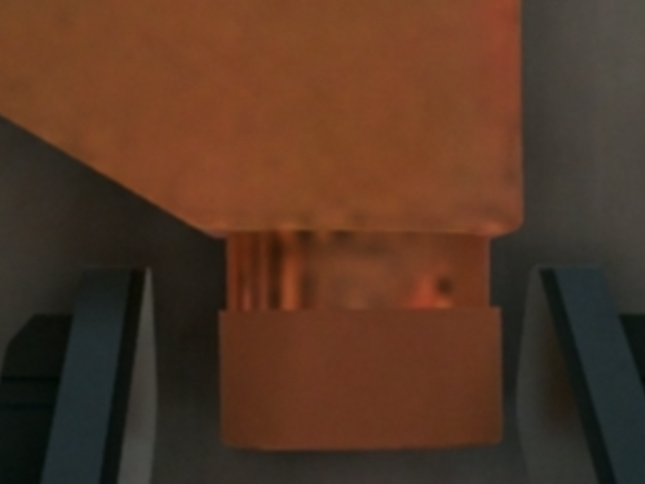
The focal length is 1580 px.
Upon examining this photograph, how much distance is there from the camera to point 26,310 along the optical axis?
7.05 inches

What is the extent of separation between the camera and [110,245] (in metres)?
0.179

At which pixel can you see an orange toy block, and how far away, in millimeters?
(194, 5), 149 millimeters

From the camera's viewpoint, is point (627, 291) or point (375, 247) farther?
point (627, 291)

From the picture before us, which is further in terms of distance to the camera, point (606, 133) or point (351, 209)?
point (606, 133)

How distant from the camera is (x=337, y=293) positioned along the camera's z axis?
0.150 m

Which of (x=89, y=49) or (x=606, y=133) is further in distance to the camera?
(x=606, y=133)

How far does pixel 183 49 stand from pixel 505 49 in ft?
0.099

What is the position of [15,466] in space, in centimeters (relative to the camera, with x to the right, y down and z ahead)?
(-2.8, 2.0, 14.2)

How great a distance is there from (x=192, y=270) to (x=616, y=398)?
0.055m

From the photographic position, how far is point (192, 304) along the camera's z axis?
0.179 m

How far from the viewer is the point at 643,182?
7.10 inches

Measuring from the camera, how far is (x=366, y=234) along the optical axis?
150mm

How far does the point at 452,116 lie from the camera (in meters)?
0.148

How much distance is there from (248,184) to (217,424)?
0.134 feet

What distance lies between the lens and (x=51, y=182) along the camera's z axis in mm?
180

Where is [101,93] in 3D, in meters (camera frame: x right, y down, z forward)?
(-0.021, -0.014, 0.148)

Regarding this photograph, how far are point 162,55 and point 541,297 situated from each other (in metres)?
0.046
